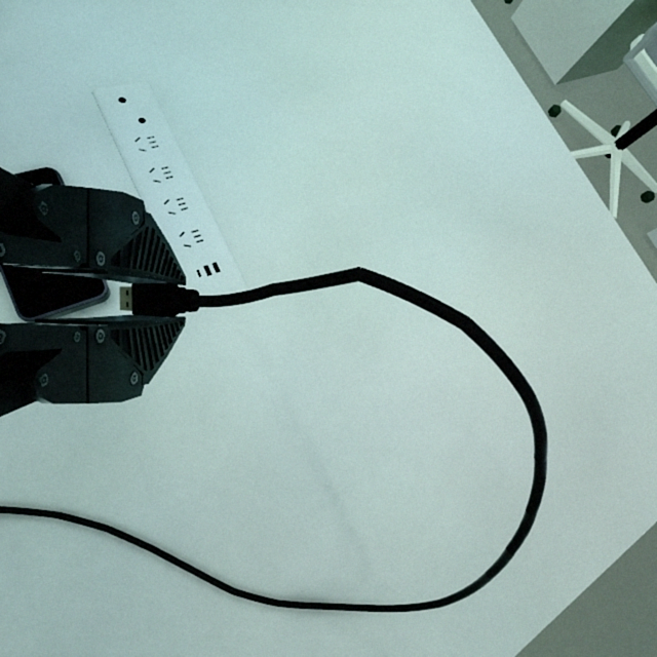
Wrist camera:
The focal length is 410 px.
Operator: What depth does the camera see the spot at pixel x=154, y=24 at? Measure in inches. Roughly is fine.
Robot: 20
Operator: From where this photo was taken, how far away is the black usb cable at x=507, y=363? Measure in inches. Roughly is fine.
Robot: 6
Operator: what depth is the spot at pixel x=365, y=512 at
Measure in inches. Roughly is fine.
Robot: 16
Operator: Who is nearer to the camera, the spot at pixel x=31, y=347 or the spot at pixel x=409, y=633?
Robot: spot at pixel x=31, y=347
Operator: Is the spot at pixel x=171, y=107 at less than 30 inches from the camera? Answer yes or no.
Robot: yes
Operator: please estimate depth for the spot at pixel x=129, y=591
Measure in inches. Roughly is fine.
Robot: 14
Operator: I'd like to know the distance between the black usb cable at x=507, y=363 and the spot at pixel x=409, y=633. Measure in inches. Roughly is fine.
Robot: 15
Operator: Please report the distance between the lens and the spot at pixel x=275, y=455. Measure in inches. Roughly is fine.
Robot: 16
